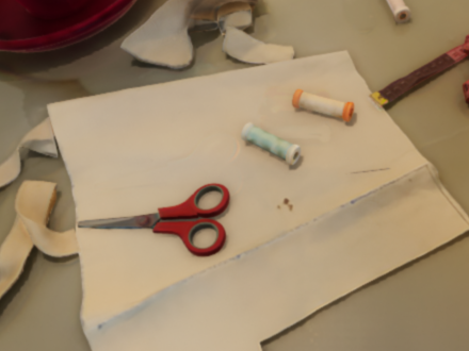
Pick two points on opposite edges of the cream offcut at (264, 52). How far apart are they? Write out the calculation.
Physical span: about 7.5 cm
Edge pixels: (223, 39), (287, 60)
Span in pixels = sqrt((287 - 223)^2 + (60 - 39)^2) = 67 px
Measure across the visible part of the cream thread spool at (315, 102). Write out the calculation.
Physical span: about 5.9 cm
Edge pixels: (293, 97), (352, 112)
Span in pixels = sqrt((352 - 293)^2 + (112 - 97)^2) = 61 px
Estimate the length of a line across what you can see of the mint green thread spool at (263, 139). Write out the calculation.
Physical span: about 5.8 cm
Edge pixels: (243, 129), (298, 157)
Span in pixels = sqrt((298 - 243)^2 + (157 - 129)^2) = 62 px
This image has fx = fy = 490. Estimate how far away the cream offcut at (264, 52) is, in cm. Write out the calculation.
Distance = focal length * physical span / span in pixels = 490 * 7.5 / 67 = 54.9 cm
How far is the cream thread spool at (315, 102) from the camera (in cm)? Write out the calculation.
Distance = focal length * physical span / span in pixels = 490 * 5.9 / 61 = 47.4 cm
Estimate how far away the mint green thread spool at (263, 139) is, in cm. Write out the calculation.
Distance = focal length * physical span / span in pixels = 490 * 5.8 / 62 = 45.8 cm
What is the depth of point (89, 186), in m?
0.45
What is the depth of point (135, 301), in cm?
36.5
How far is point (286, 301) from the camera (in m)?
0.36
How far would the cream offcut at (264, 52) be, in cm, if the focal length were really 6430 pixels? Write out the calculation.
Distance = focal length * physical span / span in pixels = 6430 * 7.5 / 67 = 719.8 cm
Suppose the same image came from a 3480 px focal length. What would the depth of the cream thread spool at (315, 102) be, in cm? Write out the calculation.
Distance = focal length * physical span / span in pixels = 3480 * 5.9 / 61 = 336.6 cm
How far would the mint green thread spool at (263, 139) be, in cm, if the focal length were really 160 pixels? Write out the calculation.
Distance = focal length * physical span / span in pixels = 160 * 5.8 / 62 = 15.0 cm
